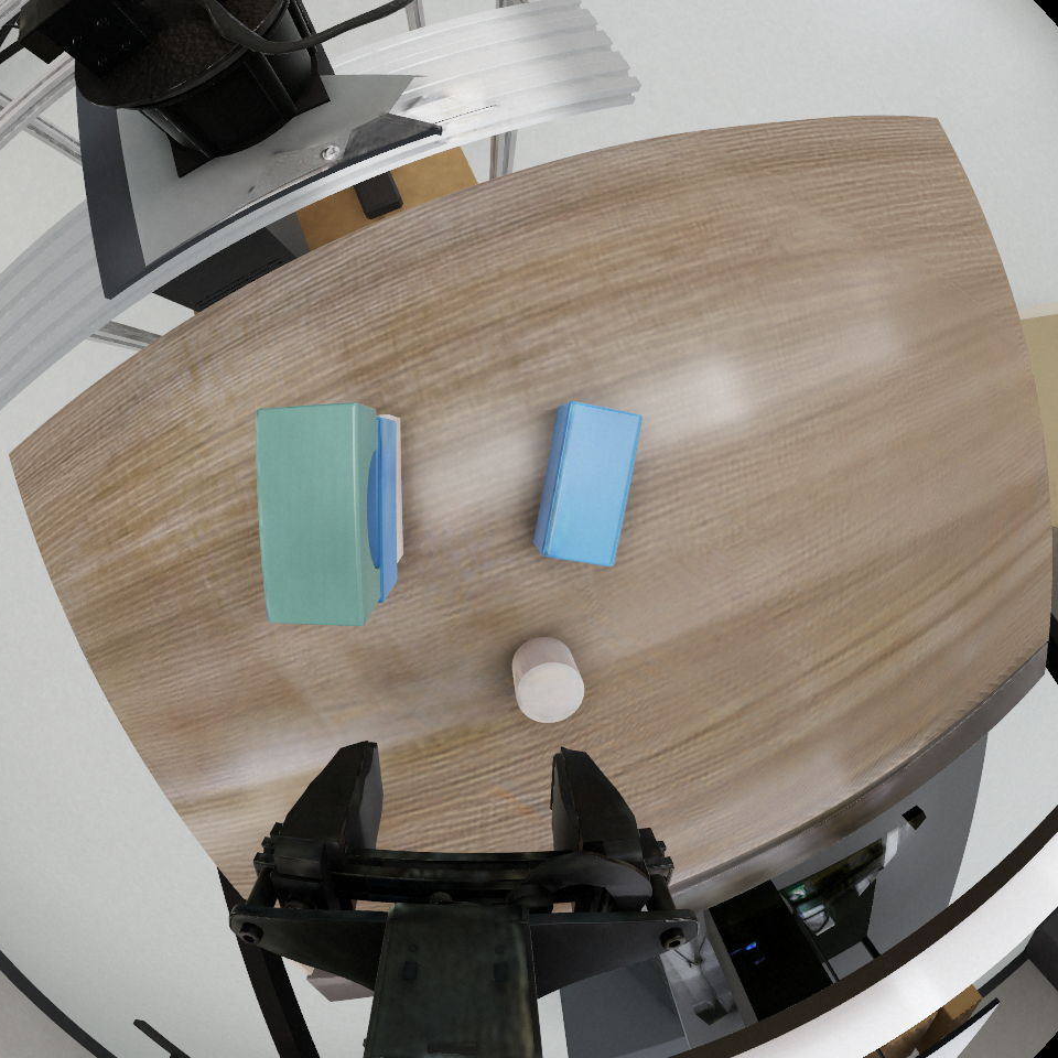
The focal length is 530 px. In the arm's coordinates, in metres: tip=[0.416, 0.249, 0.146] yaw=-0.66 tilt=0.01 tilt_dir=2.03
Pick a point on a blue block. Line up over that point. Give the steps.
Blue block: pixel (590, 492)
Where the gripper would land: (470, 661)
Gap right in the picture ≈ 0.045 m
Gap up in the picture ≈ 0.082 m
Picture right, in the arm's axes = (cos(yaw), sin(yaw)) = (cos(-0.66), sin(-0.66)) = (0.790, -0.613)
Picture up, in the arm's axes = (-sin(yaw), cos(yaw)) = (0.613, 0.790)
Move = gap right × picture right + gap up × picture up = 0.045 × (0.790, -0.613) + 0.082 × (0.613, 0.790) = (0.086, 0.037) m
Target = tip + move = (0.416, 0.249) + (0.086, 0.037) = (0.502, 0.286) m
Distance to move = √(0.086² + 0.037²) = 0.094 m
Lined up before the move (within 0.02 m)? 0.094 ≥ 0.02, so no
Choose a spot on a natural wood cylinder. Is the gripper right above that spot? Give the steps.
Natural wood cylinder: pixel (557, 694)
Where the gripper would land: (470, 661)
Gap right in the picture ≈ 0.036 m
Gap up in the picture ≈ -0.002 m
Picture right, in the arm's axes = (cos(yaw), sin(yaw)) = (cos(-0.66), sin(-0.66)) = (0.790, -0.613)
Picture up, in the arm's axes = (-sin(yaw), cos(yaw)) = (0.613, 0.790)
Move = gap right × picture right + gap up × picture up = 0.036 × (0.790, -0.613) + (-0.002) × (0.613, 0.790) = (0.027, -0.024) m
Target = tip + move = (0.416, 0.249) + (0.027, -0.024) = (0.443, 0.225) m
Distance to move = √(0.027² + (-0.024)²) = 0.036 m
Lined up (within 0.02 m)? 0.036 ≥ 0.02, so no
